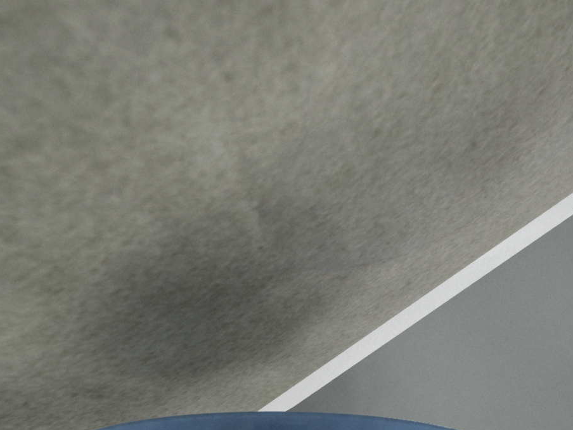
**Question:** Can you estimate how far pixel column 265, row 44 is from pixel column 253, row 355? Use inches.
**Answer:** Just about 10 inches.

**Question:** Next, the distance between pixel column 527, row 196 and pixel column 373, row 103. Use inches.
**Answer:** Roughly 10 inches in a straight line.

**Question:** Could you estimate how far pixel column 265, row 44 is from the camera? Use inches.
**Answer:** It's about 6 inches away.

**Question:** Pixel column 220, row 427 and pixel column 470, row 103: distance? Use inches.
**Answer:** Straight line: 7 inches.

**Question:** For this photo, is pixel column 527, row 196 or pixel column 470, row 103 closer to the camera?
**Answer:** Looks like pixel column 470, row 103.

**Question:** Find the depth of pixel column 32, row 385. Use inches.
**Answer:** That's 9 inches.

**Question:** Estimate the camera's range to pixel column 253, row 355. Use inches.
**Answer:** 14 inches or so.

**Question:** Depth ordering question: pixel column 220, row 427 in front of pixel column 373, row 103 relative to the camera? (yes/no)
**Answer:** Yes

